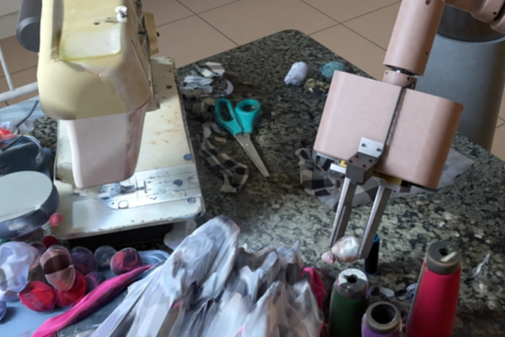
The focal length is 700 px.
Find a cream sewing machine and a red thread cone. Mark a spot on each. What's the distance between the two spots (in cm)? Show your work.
Cream sewing machine: at (105, 136), depth ≈ 75.6 cm
Red thread cone: at (423, 328), depth ≈ 73.3 cm
Difference across the image ≈ 39.6 cm
Depth difference = 75.6 - 73.3 = 2.3 cm
Total distance = √(difference across the image² + depth difference²) = √(39.6² + 2.3²) = 39.7 cm
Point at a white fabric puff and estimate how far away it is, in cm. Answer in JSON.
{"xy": [343, 252], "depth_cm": 77.9}
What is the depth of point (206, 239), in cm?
69.5
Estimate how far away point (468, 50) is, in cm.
122.7
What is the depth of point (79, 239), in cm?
86.0
